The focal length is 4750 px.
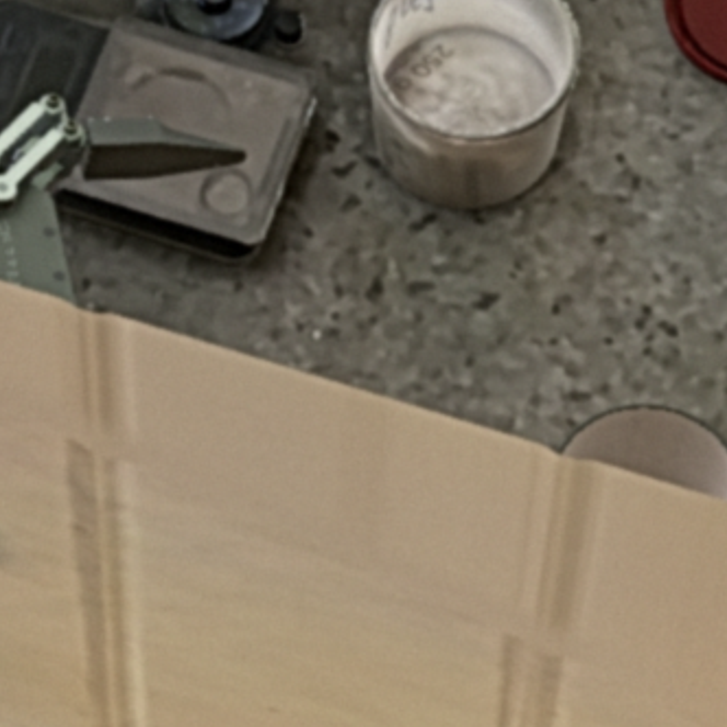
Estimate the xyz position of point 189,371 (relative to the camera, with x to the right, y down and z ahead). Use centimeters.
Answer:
(-3.7, 0.2, 100.0)

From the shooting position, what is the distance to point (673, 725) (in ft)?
3.560

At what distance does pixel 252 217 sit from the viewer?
74.51 inches

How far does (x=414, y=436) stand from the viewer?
39.10 inches

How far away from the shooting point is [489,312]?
1909 millimetres

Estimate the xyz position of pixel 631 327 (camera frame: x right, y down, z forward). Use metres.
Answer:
(0.108, -0.015, 1.907)

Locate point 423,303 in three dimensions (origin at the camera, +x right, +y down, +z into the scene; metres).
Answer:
(0.024, -0.024, 1.910)

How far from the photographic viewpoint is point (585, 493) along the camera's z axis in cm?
99.1

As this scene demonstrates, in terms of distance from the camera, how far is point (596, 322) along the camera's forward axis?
6.258ft

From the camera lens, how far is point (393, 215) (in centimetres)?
192.7

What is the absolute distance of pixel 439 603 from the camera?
106.6 cm

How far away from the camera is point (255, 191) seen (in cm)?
189.8
